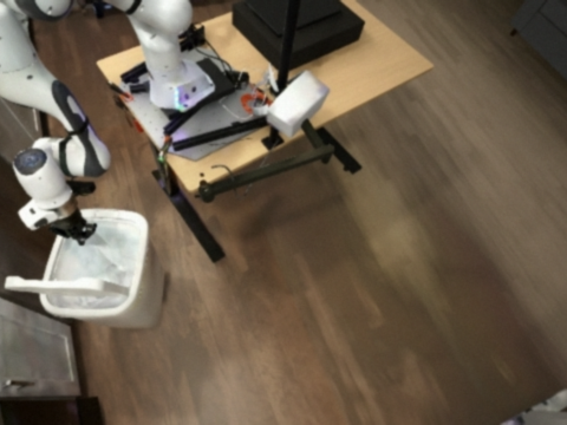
When the spot at pixel x=466, y=319 and the white trash bin @ x=117, y=281 are compared by camera distance, the farther is the spot at pixel x=466, y=319.
The camera is separated from the cabinet door @ x=45, y=350 by 123 cm.
The depth of the spot at pixel x=354, y=390 is 164 cm.
The z-distance from the camera to the spot at pixel x=181, y=388 is 154 cm.
The distance between the lens and the spot at pixel x=323, y=33 is 139 cm.
In the comparison between the spot at pixel x=20, y=111 and the spot at pixel x=32, y=400, the closer to the camera is the spot at pixel x=32, y=400.
The spot at pixel x=389, y=231 lies at roughly 207 cm from the camera.
